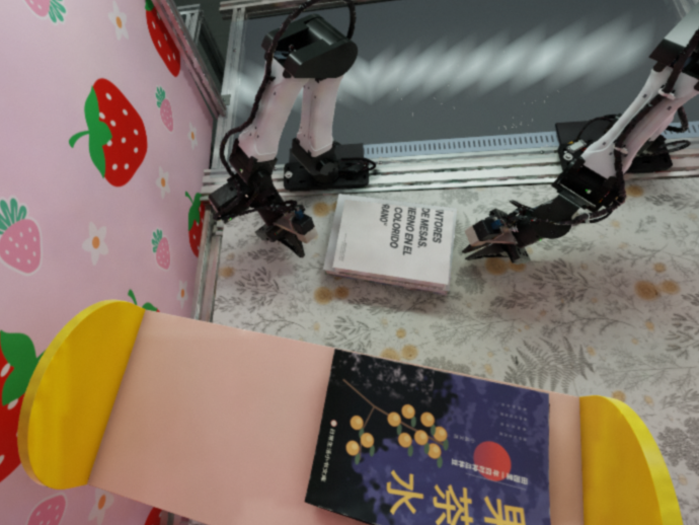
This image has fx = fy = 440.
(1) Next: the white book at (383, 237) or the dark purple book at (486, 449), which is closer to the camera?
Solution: the dark purple book
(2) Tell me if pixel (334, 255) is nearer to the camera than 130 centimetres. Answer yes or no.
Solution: yes
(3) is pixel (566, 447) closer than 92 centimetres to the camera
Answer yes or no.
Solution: yes
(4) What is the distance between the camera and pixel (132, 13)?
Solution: 70.6 centimetres
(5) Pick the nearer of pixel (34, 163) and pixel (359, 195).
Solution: pixel (34, 163)
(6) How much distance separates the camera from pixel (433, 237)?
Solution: 89.7 centimetres
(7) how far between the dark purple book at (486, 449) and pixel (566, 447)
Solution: 8.2 centimetres
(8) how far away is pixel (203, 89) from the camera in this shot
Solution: 100.9 centimetres
